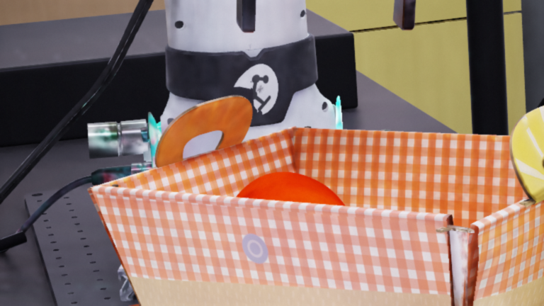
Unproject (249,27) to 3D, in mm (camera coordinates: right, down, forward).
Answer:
(-12, -69, 914)

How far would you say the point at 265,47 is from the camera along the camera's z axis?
1.25 metres

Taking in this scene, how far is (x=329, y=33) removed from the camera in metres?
1.93

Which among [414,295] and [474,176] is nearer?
[414,295]

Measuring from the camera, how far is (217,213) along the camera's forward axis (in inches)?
34.52

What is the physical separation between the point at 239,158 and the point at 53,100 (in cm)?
86.9

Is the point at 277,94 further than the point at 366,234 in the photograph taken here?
Yes

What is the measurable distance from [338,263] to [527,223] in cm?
9.7

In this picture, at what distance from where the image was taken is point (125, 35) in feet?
4.03

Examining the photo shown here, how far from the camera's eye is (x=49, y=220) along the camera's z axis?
58.59 inches

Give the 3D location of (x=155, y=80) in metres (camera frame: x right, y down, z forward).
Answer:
(-0.133, -0.083, 1.885)

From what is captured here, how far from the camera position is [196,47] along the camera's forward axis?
1.25 meters

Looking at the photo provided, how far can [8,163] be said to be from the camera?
178.7cm

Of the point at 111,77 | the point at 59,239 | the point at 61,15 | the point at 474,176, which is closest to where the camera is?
the point at 474,176

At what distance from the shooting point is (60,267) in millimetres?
1346

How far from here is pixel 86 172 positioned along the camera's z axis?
1719 mm

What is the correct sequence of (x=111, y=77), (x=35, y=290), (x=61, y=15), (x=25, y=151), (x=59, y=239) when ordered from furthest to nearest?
(x=61, y=15) > (x=25, y=151) > (x=59, y=239) > (x=35, y=290) > (x=111, y=77)

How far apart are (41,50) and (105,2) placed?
835 millimetres

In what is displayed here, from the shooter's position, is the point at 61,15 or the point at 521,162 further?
the point at 61,15

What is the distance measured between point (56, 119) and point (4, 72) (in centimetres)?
7.9

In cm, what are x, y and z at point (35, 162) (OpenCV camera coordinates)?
(-17.9, 0.7, 124.6)

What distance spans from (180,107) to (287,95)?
0.280 feet

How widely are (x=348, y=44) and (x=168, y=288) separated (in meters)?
1.02
